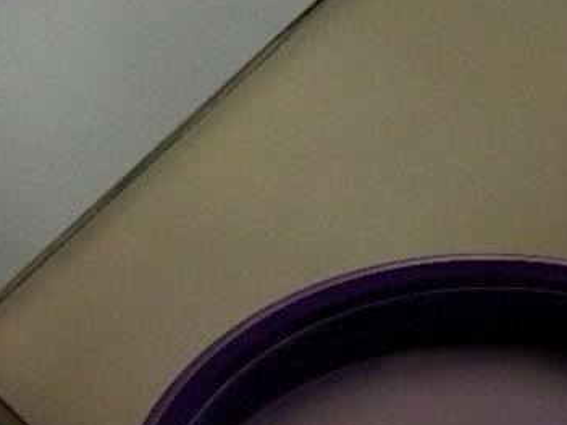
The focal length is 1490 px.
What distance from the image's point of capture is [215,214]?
1.947m

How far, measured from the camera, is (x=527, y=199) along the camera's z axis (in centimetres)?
198.8

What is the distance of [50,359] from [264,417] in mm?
1813

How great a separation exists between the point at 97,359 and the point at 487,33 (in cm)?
66.5

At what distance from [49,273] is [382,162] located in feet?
1.503

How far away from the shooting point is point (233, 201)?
194.6 centimetres

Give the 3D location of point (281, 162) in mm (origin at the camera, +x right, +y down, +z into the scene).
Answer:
(-2, -65, 1940)

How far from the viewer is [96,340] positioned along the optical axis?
1.973 m

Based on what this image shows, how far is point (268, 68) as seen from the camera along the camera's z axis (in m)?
1.907

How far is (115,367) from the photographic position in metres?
1.986

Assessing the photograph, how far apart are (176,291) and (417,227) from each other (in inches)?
13.00

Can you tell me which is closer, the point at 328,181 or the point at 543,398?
the point at 543,398

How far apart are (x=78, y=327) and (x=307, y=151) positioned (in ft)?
1.251

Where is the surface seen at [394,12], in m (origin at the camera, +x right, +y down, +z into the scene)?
(0.142, -0.254, 1.906)

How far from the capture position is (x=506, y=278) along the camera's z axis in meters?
0.199

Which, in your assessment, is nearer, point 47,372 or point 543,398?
point 543,398

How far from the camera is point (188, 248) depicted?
195.5 cm

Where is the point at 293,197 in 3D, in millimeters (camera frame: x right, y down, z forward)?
(13, -19, 1953)

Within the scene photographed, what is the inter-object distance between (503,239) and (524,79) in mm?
216

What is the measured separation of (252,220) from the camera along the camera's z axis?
6.414 ft
